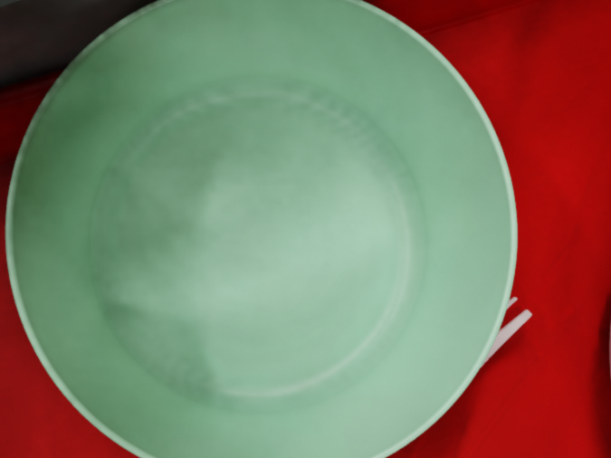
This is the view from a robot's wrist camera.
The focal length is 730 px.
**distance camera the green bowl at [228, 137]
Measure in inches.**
Around 8.6 inches.

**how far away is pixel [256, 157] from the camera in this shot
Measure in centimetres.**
Around 21.9 centimetres.

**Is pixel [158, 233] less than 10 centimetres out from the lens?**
No.

